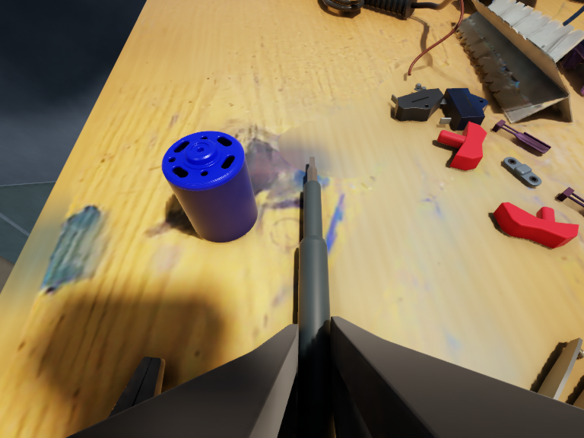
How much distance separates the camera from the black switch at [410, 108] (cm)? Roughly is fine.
approx. 15 cm
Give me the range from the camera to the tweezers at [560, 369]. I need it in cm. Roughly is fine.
approx. 8 cm
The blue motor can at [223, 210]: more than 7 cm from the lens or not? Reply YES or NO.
YES
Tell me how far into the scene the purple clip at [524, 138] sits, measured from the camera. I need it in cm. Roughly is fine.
approx. 14 cm
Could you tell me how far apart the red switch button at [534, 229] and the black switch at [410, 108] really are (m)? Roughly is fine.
approx. 0.08 m
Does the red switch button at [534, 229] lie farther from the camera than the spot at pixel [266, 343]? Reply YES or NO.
YES
